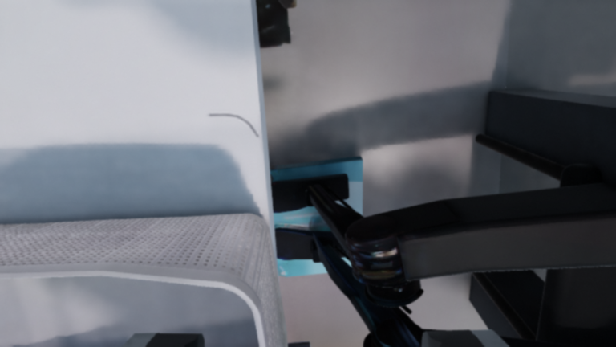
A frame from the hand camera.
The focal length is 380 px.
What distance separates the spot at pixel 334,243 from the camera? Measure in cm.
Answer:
105.6
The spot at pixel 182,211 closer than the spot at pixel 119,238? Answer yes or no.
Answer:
no
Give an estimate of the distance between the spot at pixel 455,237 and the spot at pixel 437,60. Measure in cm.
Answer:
61.6
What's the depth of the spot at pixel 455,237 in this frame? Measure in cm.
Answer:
55.3
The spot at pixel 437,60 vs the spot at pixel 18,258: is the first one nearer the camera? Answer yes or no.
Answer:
no
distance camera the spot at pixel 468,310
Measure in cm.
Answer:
121.0
